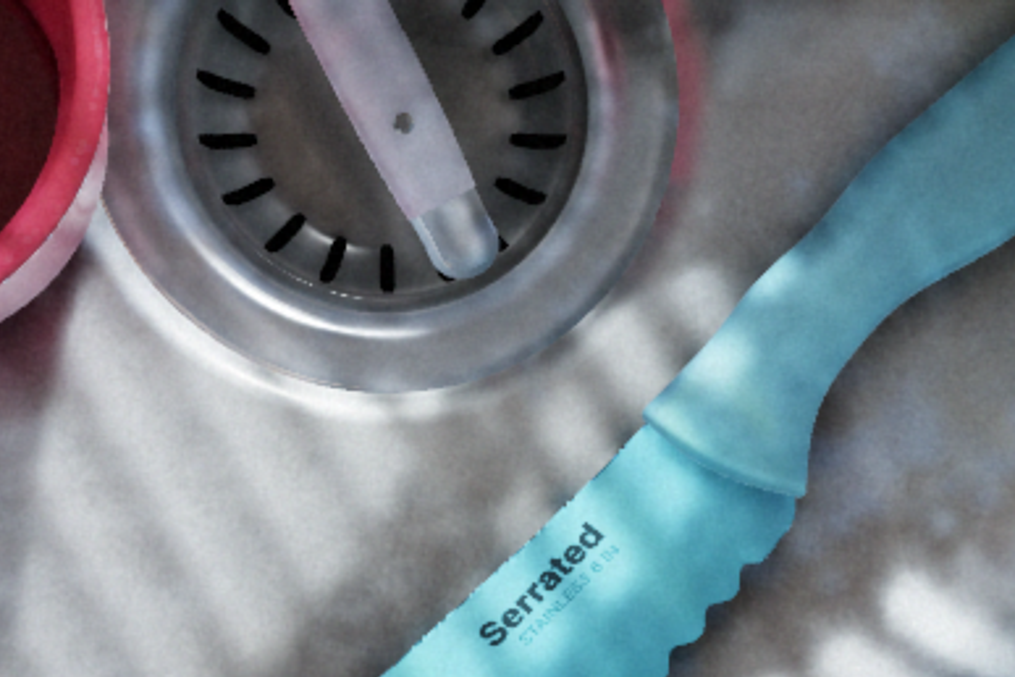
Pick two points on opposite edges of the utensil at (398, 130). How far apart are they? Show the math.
Real size ≈ 1.7 cm
Endpoints: (365, 147), (443, 108)
Size in pixels = √((443 − 365)² + (147 − 108)²) = 87 px
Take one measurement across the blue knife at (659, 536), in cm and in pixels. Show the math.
Real size ≈ 3.4 cm
Endpoints: (595, 475), (726, 600)
Size in pixels = √((726 − 595)² + (600 − 475)²) = 181 px
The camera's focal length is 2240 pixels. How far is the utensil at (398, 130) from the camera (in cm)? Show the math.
Depth = focal length × real size / size in pixels = 2240 × 1.7 / 87 = 43.8 cm
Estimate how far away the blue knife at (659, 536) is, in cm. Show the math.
Depth = focal length × real size / size in pixels = 2240 × 3.4 / 181 = 42.1 cm
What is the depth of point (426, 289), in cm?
44.0
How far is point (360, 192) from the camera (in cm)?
45.2
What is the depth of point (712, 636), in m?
0.431
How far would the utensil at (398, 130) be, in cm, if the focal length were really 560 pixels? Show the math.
Depth = focal length × real size / size in pixels = 560 × 1.7 / 87 = 10.9 cm
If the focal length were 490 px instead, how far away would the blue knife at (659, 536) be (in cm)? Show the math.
Depth = focal length × real size / size in pixels = 490 × 3.4 / 181 = 9.2 cm
